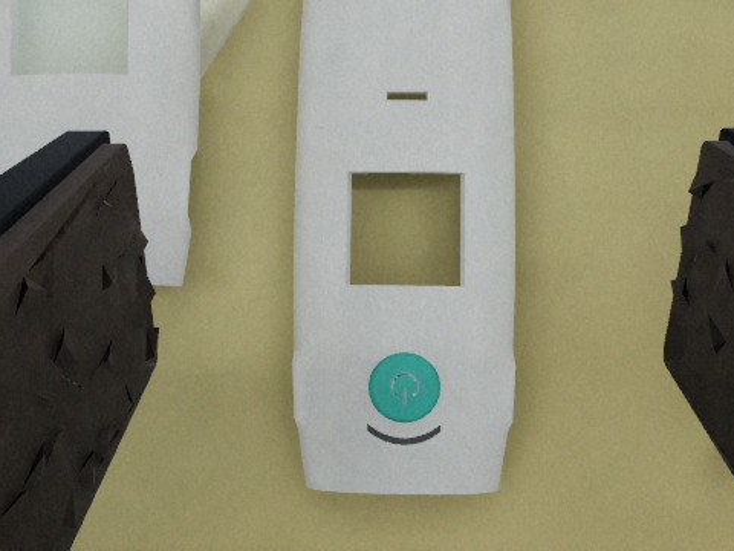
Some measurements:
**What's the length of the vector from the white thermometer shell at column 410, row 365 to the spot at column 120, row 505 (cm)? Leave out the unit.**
5.9

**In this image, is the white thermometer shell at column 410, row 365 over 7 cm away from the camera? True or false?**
True

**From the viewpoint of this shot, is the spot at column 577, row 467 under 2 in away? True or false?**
False

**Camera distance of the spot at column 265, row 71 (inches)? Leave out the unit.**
5.8

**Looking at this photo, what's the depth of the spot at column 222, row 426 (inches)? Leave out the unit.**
5.6

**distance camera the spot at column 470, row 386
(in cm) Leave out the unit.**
13.3

